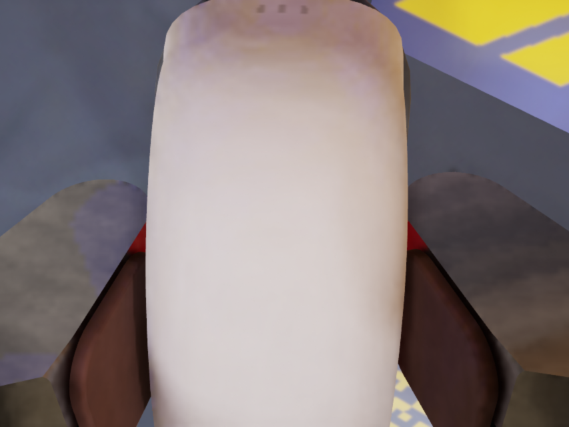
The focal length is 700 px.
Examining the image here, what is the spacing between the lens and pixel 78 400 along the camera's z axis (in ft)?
0.34

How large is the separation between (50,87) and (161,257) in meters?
0.12

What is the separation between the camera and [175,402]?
113 millimetres

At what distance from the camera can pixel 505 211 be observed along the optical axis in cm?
12.4

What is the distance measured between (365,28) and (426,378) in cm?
6.3

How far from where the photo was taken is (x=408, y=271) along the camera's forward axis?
12.1 cm

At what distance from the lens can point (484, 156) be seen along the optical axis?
21.1 cm

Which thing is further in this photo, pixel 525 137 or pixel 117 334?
pixel 525 137

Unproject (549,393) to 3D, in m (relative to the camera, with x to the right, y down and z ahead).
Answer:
(0.037, 0.025, 0.099)

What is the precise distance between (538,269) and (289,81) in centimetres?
5.0

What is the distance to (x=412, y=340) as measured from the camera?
0.13 m

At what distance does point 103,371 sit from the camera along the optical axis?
0.358 ft

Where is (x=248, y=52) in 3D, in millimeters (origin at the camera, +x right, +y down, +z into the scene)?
(-6, -25, 107)

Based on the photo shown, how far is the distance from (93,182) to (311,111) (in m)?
0.05

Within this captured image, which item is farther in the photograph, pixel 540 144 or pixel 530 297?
pixel 540 144

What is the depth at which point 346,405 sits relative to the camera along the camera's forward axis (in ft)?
0.36

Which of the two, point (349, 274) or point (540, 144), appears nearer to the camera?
point (349, 274)

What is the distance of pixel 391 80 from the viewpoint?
11.0cm

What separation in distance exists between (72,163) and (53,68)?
0.095ft

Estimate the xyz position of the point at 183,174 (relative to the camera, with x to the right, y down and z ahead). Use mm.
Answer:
(-15, -6, 101)

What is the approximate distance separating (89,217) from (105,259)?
0.01m
